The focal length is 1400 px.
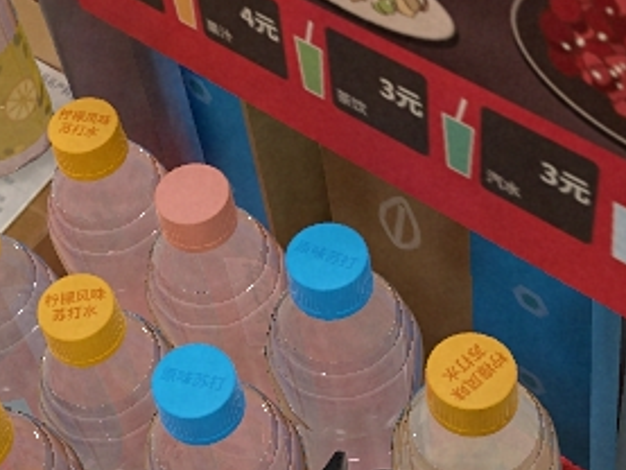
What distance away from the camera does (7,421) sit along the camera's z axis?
506 millimetres

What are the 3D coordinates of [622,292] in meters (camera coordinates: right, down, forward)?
(0.100, 0.018, 0.476)

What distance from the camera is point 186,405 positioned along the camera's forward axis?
0.48 metres

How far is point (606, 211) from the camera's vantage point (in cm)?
45.0

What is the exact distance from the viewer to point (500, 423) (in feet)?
1.61

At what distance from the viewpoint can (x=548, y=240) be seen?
0.48 m

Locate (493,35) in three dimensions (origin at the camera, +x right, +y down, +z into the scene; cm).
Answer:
(5.3, -6.0, 42.6)

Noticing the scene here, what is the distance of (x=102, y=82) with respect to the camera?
655mm

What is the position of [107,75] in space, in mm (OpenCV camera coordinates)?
(-97, -75, 654)

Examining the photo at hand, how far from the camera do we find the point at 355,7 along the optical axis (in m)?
0.46

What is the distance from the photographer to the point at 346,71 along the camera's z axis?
1.616 feet

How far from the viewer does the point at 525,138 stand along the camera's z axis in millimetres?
452
